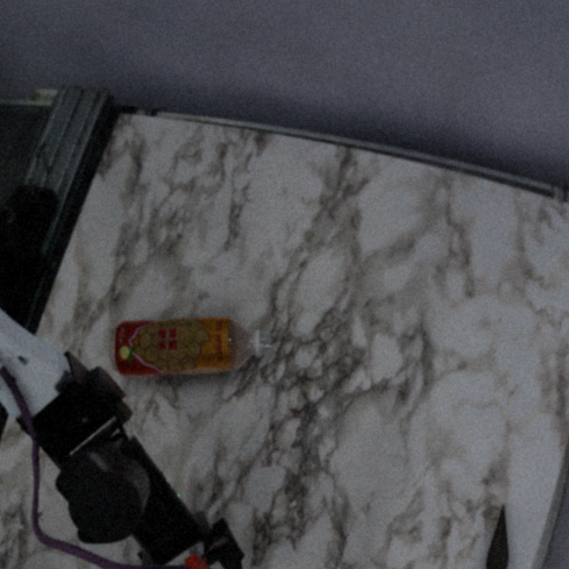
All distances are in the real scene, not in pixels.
Give an estimate of the distance between the spot at pixel (182, 505) and the spot at pixel (5, 470).
Answer:
345 millimeters
How distant is the spot at pixel (488, 333) from the spot at pixel (153, 146)?
Answer:
Somewhere around 519 millimeters.
So is the spot at pixel (182, 505) further from the camera than 200 millimeters, would you say?
Answer:
Yes
Not the pixel distance, the real one: how far is the spot at pixel (269, 275) from the spot at pixel (157, 281)?
Answer:
roughly 146 millimeters
What's the distance to the spot at pixel (153, 146) from the camera position?
Answer:
About 811 millimeters from the camera.
Please verify whether the lens is less than 1600 millimeters from the spot at pixel (488, 333).
Answer:
Yes
Compute the depth of the spot at pixel (5, 470) in camera coordinates.
Answer:
Estimated at 686 millimeters.
